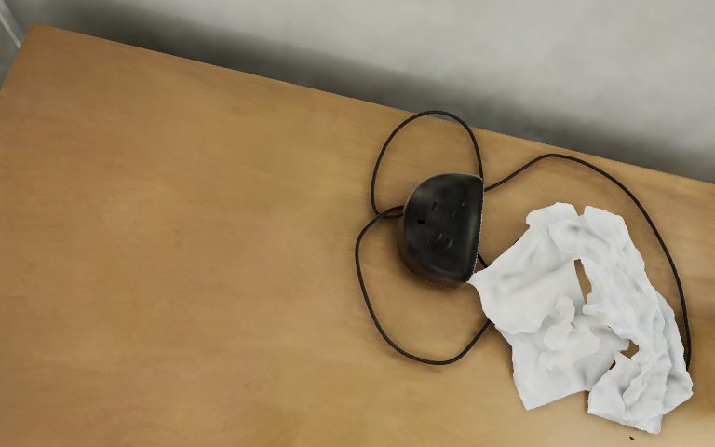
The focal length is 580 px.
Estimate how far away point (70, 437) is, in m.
0.441
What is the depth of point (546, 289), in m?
0.477
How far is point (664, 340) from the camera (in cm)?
51.0
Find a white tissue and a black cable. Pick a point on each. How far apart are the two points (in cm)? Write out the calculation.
White tissue: at (548, 343), depth ≈ 46.0 cm
Black cable: at (478, 335), depth ≈ 50.1 cm
Offset in the image plane ≈ 4.7 cm
Depth offset = 50.1 - 46.0 = 4.1 cm
Straight-line distance = √(offset in the image plane² + depth offset²) = √(4.7² + 4.1²) = 6.2 cm
